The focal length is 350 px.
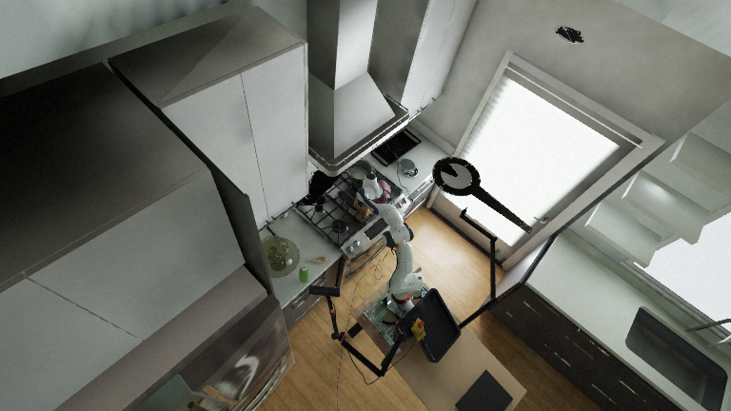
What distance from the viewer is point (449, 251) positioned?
12.505ft

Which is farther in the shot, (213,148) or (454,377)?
(454,377)

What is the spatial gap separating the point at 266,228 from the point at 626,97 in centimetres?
254.5

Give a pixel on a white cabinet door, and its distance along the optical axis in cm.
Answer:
[440,78], 278.2 cm

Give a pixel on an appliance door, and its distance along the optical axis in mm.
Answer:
(213, 369), 1382 mm

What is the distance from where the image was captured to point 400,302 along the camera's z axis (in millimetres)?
2471

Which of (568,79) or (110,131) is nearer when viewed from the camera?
(110,131)

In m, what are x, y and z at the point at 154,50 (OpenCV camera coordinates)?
(-0.762, -0.559, 1.260)

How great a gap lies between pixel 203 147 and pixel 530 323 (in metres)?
2.937

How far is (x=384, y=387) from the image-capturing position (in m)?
3.001

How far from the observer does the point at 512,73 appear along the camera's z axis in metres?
2.501

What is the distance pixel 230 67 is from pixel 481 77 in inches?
80.43

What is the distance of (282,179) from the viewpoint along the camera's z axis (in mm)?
1942

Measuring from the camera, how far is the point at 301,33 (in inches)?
70.87

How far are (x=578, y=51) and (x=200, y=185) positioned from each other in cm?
229.6

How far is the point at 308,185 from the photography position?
2291 millimetres

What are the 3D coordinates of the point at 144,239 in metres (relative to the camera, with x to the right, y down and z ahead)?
(-0.633, 0.097, 0.997)

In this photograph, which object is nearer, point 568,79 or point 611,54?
point 611,54

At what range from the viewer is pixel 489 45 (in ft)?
8.207
